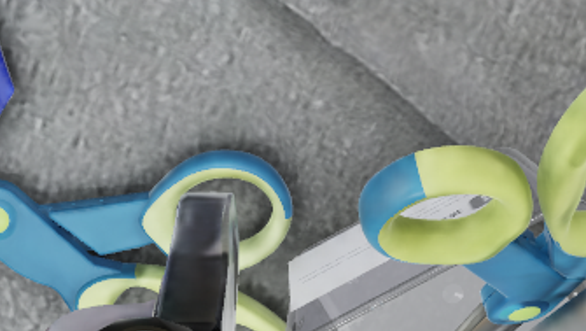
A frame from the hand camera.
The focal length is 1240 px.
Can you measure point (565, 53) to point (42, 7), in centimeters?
Approximately 17.2 centimetres.
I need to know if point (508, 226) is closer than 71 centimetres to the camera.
Yes.
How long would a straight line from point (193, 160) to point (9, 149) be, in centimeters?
Approximately 6.1 centimetres.
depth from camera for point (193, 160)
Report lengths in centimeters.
Approximately 40.4 centimetres.
